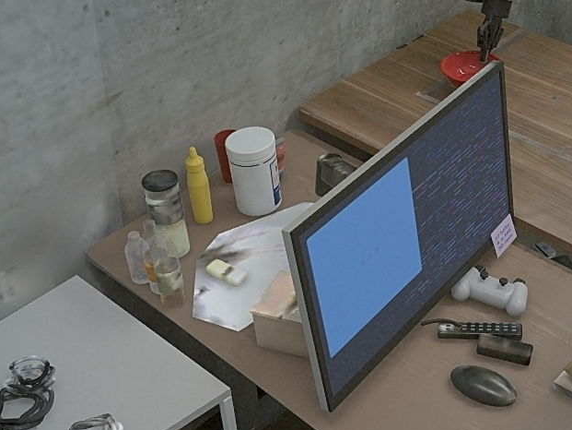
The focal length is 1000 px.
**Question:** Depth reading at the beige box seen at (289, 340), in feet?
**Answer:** About 6.5 feet

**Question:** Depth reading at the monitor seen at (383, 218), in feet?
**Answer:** About 5.9 feet

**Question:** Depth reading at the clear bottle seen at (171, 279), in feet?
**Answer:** About 6.8 feet

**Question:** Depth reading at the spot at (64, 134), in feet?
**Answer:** About 7.1 feet

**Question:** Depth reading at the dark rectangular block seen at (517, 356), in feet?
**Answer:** About 6.3 feet

